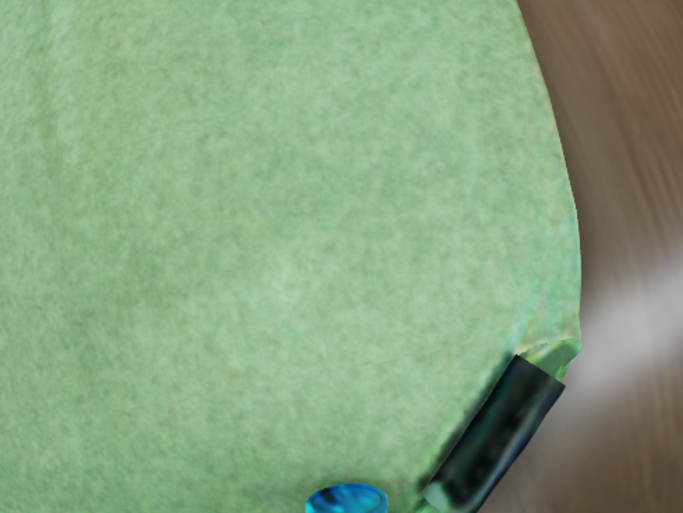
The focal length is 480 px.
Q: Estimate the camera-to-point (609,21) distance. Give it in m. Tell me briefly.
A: Point (609,21) sits about 0.13 m away.
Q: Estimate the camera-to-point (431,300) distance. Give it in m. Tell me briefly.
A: Point (431,300) sits about 0.13 m away.
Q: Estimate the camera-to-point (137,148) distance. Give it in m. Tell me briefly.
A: Point (137,148) sits about 0.13 m away.
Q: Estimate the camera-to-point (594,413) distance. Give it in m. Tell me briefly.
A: Point (594,413) sits about 0.13 m away.
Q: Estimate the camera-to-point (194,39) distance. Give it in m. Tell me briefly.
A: Point (194,39) sits about 0.13 m away.
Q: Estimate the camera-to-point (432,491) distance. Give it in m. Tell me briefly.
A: Point (432,491) sits about 0.12 m away.
